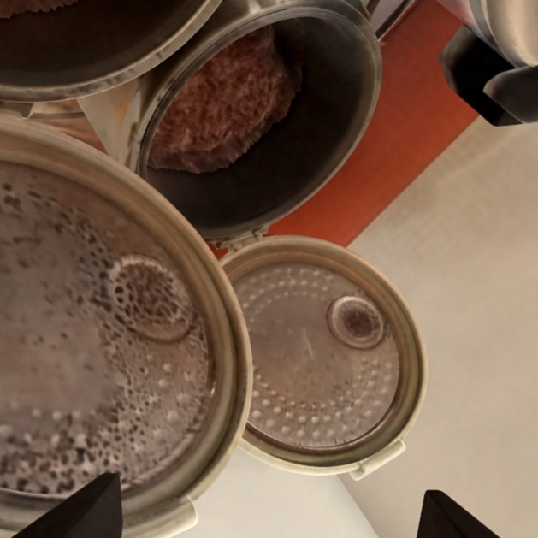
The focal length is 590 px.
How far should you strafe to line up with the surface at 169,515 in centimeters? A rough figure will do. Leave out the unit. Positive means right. -5
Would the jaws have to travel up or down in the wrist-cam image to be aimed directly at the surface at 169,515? down
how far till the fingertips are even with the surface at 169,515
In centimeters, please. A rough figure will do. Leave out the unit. 13
